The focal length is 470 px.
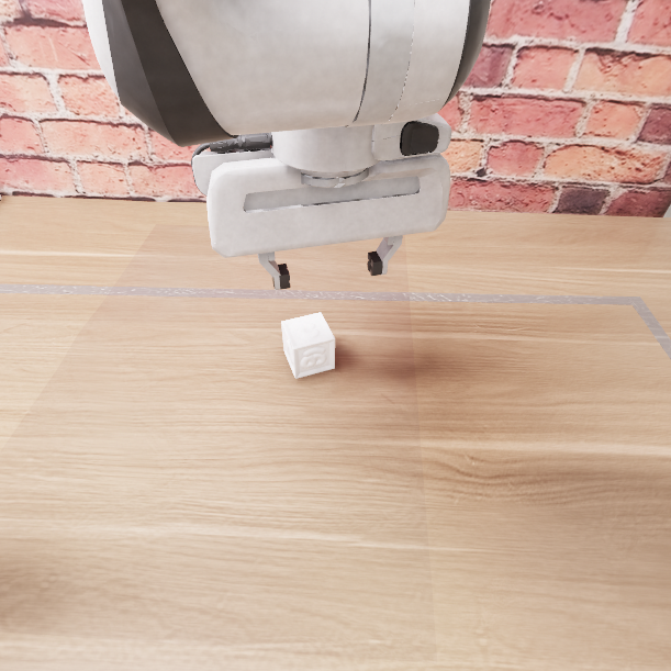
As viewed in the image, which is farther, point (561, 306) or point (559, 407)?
point (561, 306)

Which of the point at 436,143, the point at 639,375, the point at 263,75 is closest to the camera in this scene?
the point at 263,75

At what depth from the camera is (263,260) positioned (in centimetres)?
40.1

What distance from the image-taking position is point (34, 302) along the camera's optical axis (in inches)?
26.47

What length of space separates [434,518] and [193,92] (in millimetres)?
395

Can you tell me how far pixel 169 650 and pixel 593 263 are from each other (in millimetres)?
760

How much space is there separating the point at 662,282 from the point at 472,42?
67.1 centimetres

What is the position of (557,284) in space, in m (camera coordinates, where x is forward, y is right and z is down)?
(0.710, 0.337, -0.077)

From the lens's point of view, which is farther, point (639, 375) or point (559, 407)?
point (639, 375)

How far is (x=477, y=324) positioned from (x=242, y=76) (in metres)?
0.512

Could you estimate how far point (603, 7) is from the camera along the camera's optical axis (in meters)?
0.673

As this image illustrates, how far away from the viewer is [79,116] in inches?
31.84

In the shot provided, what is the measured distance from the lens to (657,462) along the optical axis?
19.03 inches

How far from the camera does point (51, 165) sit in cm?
86.6

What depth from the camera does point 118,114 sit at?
800 millimetres

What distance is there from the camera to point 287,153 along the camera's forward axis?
1.087 ft

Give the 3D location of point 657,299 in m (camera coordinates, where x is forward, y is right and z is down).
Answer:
(0.685, 0.472, -0.053)
